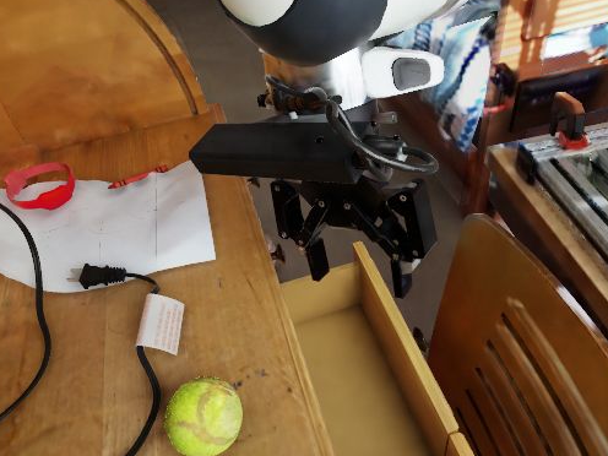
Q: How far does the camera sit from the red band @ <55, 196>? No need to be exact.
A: 66cm
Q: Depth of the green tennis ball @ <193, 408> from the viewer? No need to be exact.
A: 40cm
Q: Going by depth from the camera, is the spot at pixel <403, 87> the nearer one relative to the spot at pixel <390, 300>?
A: yep
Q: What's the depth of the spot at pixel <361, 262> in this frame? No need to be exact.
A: 62cm
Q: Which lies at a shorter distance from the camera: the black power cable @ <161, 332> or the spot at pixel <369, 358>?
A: the black power cable @ <161, 332>
